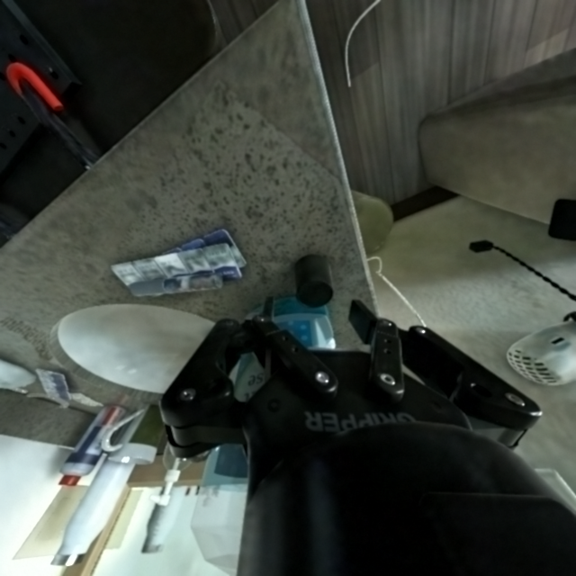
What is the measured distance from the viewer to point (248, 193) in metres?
0.168

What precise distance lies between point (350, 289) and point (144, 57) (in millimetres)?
343

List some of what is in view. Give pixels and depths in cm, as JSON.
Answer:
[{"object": "tall white bottle", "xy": [101, 510], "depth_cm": 40.4}, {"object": "black bottle cap", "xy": [306, 273], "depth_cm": 18.5}]

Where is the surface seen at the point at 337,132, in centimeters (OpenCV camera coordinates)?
(23.1, -71.7, 83.2)

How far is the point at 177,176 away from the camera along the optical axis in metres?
0.160

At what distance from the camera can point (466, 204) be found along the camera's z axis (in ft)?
2.499

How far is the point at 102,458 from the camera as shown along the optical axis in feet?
1.850

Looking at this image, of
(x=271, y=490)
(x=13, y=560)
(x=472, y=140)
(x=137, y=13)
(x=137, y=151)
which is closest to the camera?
(x=271, y=490)

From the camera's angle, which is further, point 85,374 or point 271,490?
point 85,374

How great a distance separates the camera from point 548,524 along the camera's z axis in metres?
0.023

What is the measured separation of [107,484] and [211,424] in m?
0.683

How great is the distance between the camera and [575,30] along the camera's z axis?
649mm

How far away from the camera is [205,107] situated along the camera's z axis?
5.21 inches

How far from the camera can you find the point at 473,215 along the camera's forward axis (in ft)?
2.293

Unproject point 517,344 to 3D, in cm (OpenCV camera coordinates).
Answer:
(42.6, 10.4, 33.3)

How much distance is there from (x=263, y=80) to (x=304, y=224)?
0.104 meters

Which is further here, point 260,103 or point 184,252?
point 184,252

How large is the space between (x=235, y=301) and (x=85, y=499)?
615 millimetres
